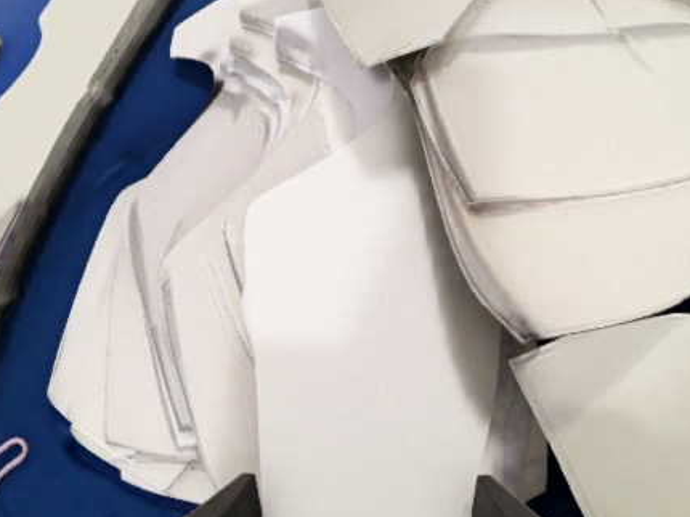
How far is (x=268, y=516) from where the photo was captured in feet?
0.370

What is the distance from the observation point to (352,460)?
0.118m

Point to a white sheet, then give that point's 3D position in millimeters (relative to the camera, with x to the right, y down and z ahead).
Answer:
(281,108), at (-22, -51, 167)

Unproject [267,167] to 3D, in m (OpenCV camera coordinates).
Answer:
(-0.024, -0.028, 0.153)

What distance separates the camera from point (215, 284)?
142 millimetres

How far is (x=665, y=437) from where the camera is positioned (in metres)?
0.085

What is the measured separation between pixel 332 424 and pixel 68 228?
0.483 ft

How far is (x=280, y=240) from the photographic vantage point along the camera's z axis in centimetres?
14.0

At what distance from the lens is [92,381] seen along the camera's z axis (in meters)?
0.157

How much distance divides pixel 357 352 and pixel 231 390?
0.036m

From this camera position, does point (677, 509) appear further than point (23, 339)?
No

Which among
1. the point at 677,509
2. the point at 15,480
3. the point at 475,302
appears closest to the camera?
the point at 677,509

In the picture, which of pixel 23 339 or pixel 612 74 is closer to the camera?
pixel 612 74

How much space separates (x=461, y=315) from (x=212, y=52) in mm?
146

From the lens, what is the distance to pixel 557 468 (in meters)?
0.119

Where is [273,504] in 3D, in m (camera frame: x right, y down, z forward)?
(-0.018, 0.060, 0.114)

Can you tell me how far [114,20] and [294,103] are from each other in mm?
122

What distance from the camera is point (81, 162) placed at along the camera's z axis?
208 millimetres
